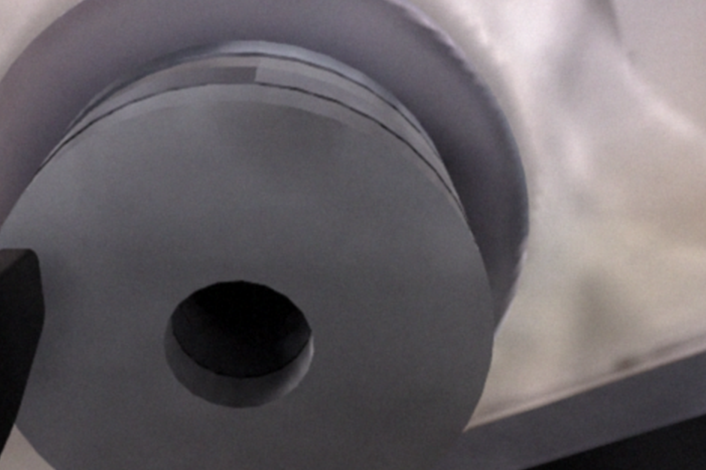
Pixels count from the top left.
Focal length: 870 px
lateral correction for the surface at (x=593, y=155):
right by 1.7 inches
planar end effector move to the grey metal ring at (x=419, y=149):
right by 0.3 inches and up by 0.5 inches
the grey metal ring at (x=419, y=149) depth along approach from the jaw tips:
0.8 inches
